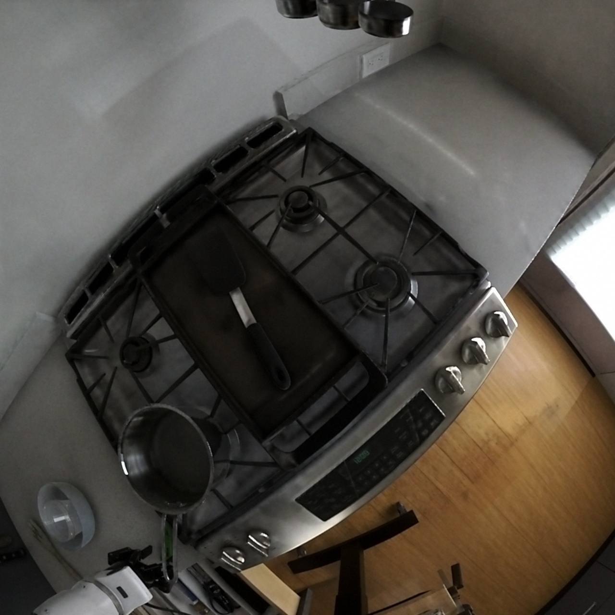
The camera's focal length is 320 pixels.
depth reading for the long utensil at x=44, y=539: 504 mm
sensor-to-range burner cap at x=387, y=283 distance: 564 mm
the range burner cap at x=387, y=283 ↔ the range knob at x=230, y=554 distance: 586 mm
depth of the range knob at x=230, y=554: 458 mm
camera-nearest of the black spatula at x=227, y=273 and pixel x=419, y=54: The black spatula at x=227, y=273
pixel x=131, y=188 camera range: 563 mm
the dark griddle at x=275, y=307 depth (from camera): 531 mm
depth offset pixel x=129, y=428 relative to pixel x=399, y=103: -262 mm
